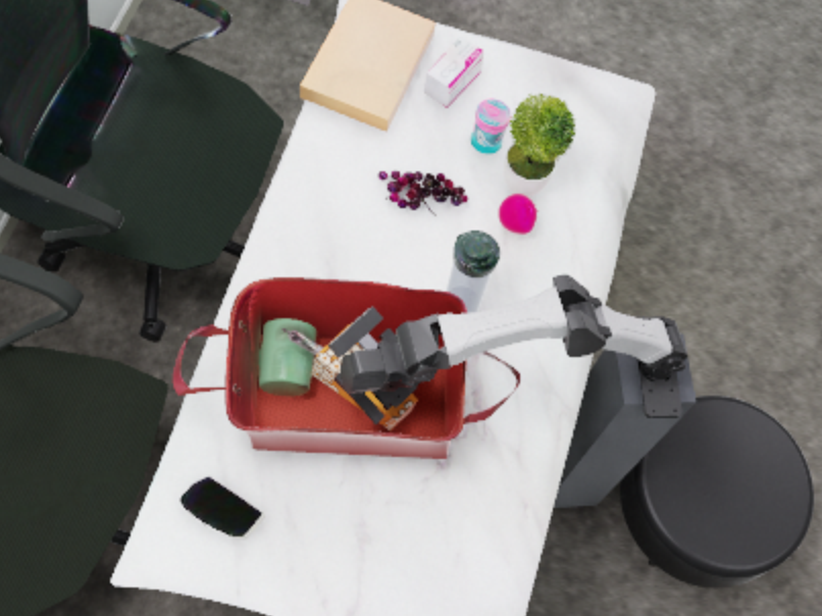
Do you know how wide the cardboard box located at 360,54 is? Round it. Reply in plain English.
Around 0.2 m, I'd say.
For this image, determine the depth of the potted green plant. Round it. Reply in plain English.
It's about 1.8 m away.
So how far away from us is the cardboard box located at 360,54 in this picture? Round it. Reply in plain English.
It's 2.0 m away.
